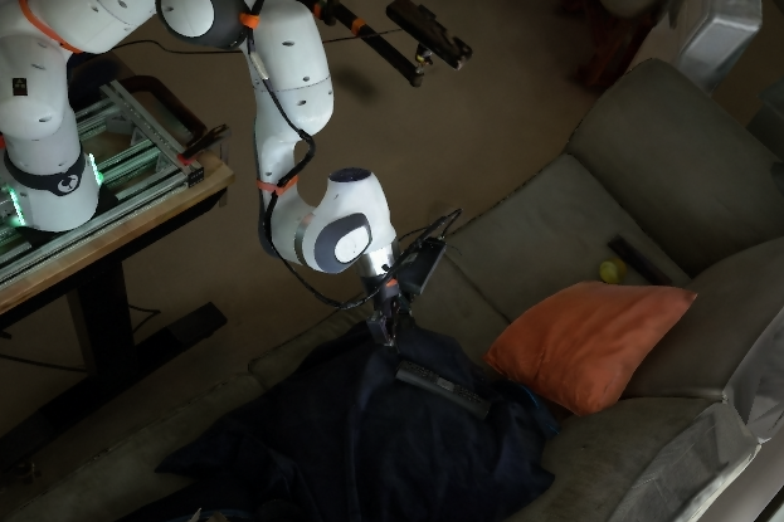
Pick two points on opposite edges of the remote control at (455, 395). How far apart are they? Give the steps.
True size ≈ 18.7 cm
Edge pixels: (398, 367), (488, 411)
Size in the image = √((488 - 398)² + (411 - 367)²) = 100 px
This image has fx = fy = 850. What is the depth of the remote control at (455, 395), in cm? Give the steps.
Distance = focal length × true size / size in the image = 850 × 18.7 / 100 = 158.9 cm
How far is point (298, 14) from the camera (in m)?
1.153
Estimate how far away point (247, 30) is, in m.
1.125
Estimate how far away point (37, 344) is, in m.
2.155
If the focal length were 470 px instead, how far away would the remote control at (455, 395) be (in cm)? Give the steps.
Distance = focal length × true size / size in the image = 470 × 18.7 / 100 = 87.9 cm
